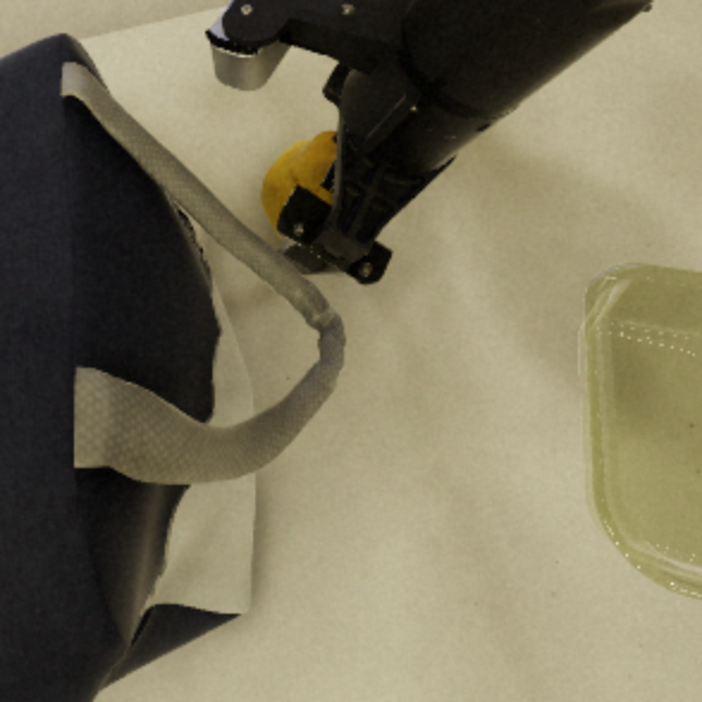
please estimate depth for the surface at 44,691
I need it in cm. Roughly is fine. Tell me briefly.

Approximately 12 cm.

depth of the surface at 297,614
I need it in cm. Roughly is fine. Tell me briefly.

About 29 cm from the camera.

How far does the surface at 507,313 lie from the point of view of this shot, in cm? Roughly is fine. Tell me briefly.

Its depth is about 33 cm.

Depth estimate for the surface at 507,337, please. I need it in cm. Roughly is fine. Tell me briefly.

Roughly 33 cm from the viewpoint.

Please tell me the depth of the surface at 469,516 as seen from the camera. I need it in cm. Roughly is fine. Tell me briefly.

The surface at 469,516 sits about 30 cm away.

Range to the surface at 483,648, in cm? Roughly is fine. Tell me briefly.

The camera is 29 cm from the surface at 483,648.

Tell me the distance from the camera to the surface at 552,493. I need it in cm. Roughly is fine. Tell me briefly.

That's 31 cm.

